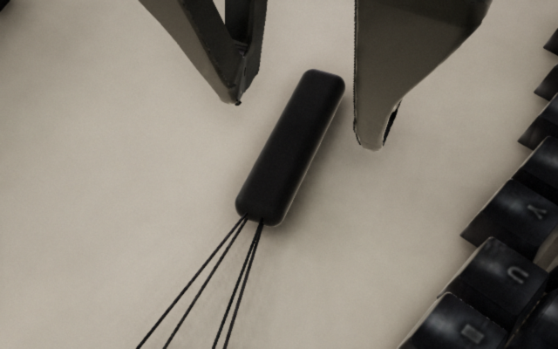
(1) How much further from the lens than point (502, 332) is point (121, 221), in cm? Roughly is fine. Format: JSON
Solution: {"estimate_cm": 3}
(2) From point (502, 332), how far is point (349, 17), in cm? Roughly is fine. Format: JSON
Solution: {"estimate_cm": 11}
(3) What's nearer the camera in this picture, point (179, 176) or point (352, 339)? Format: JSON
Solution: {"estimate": "point (352, 339)"}
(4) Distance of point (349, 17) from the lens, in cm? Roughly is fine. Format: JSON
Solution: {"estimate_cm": 24}
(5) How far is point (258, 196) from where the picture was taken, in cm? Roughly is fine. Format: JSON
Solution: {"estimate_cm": 19}
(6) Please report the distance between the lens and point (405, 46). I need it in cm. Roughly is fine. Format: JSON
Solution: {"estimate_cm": 13}
